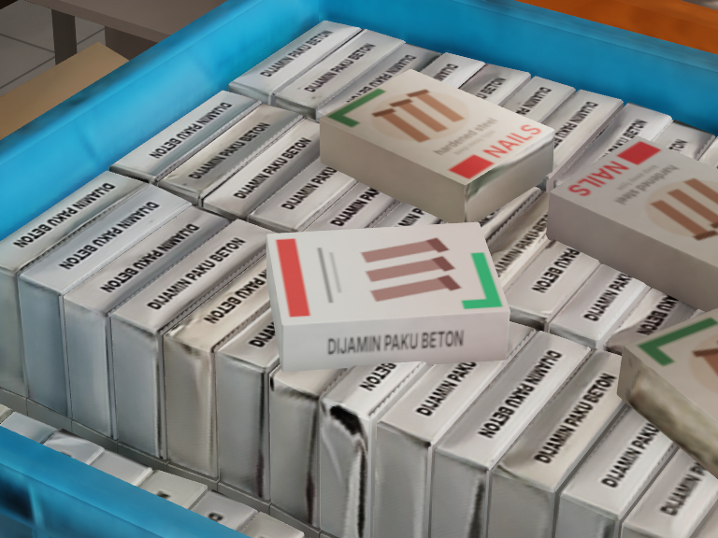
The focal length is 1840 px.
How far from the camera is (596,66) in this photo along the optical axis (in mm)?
929

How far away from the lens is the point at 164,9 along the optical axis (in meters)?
2.026

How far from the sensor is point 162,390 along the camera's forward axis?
2.530ft

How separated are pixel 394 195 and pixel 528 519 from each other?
208 millimetres

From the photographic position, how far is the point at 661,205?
80.1cm

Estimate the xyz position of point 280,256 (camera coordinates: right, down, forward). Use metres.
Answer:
(-0.033, -0.005, 0.762)

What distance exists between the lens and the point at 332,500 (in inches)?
29.24

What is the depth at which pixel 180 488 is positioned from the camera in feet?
2.544

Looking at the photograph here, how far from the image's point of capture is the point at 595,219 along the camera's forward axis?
2.614 ft

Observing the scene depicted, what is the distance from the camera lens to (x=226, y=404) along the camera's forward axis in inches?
29.77

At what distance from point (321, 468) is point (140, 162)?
207 millimetres

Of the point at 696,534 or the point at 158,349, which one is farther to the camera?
the point at 158,349

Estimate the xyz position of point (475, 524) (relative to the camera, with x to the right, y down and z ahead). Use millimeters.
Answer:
(45, 98, 705)

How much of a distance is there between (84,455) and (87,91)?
178mm

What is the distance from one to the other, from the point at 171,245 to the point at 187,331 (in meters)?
0.069

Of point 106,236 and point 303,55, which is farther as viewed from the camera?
point 303,55

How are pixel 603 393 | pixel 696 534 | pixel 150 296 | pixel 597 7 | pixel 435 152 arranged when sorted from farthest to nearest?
pixel 597 7 → pixel 435 152 → pixel 150 296 → pixel 603 393 → pixel 696 534

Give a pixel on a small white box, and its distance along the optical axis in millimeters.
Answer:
[465, 304], 735 millimeters
